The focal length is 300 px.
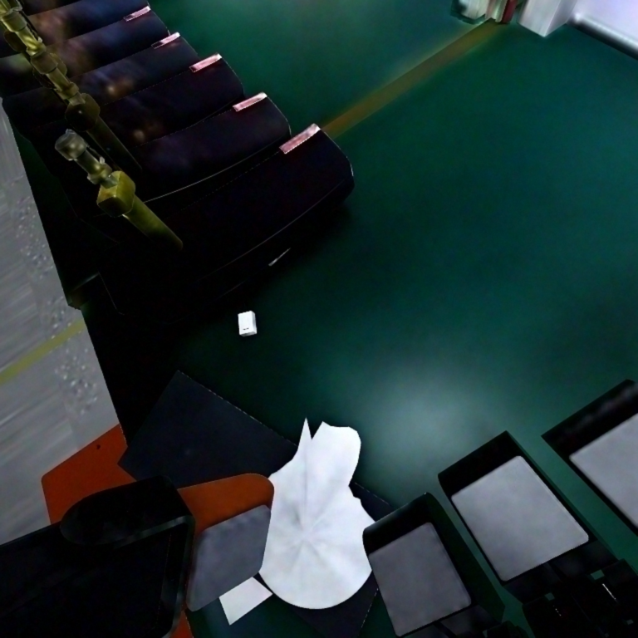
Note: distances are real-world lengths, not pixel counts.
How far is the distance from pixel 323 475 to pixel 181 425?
11.5 centimetres

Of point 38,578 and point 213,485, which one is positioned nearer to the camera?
point 38,578

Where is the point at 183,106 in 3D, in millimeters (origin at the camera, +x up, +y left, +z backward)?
(198, 127, -280)

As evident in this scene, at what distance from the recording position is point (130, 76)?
1.008 feet

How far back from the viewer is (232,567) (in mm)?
89

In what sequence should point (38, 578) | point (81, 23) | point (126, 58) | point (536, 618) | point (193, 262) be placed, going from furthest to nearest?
point (81, 23) > point (126, 58) > point (193, 262) > point (536, 618) > point (38, 578)

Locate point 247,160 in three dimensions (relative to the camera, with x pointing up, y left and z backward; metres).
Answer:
(0.134, 0.061, -0.255)

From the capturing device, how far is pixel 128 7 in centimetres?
36.7

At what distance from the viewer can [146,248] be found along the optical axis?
20.9 centimetres

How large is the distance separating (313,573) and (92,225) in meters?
0.289

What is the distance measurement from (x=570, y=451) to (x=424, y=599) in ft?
0.201

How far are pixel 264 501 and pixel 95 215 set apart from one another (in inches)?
9.46

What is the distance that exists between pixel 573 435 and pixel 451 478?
0.126 feet

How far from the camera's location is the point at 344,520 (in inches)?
7.36

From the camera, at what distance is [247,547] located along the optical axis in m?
0.092

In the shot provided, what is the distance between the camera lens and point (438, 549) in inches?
3.65

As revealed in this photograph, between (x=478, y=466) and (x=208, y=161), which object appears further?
(x=208, y=161)

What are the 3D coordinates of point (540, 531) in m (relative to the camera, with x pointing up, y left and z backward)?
(-0.058, -0.061, -0.083)

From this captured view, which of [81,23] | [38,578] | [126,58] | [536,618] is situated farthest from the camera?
[81,23]

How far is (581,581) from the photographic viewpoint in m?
0.081

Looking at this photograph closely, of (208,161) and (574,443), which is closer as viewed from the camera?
(574,443)

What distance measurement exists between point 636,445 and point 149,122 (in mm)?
373

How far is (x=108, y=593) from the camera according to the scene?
0.067 m
